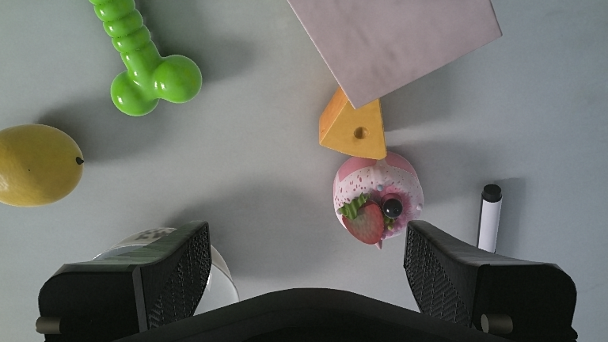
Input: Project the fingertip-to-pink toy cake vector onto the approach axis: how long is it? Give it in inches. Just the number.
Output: 4.9
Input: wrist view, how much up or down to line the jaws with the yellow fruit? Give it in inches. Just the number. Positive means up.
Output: +0.3
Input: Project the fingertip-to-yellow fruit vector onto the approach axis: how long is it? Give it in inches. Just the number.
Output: 4.6
